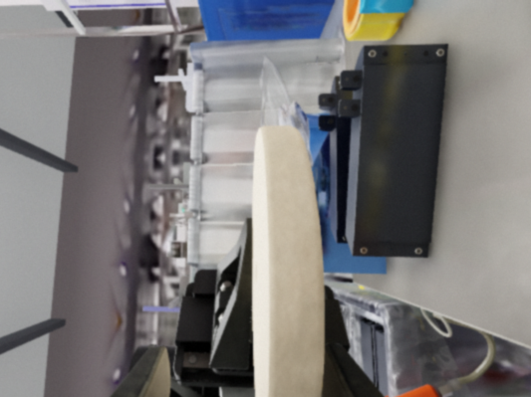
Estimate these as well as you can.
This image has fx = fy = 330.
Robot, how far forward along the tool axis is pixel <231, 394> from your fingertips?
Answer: 54mm.
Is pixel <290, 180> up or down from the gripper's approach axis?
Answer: Up.
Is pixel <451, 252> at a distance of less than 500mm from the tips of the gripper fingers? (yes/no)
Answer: Yes.
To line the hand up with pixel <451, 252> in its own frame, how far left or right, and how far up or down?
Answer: Right 206mm, down 102mm.
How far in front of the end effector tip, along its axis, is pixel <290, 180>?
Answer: 5mm.
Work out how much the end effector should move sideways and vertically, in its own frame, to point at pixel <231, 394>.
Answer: Left 2mm, down 99mm.
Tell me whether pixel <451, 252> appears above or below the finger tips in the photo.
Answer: Above.
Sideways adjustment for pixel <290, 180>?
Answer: Right 9mm.
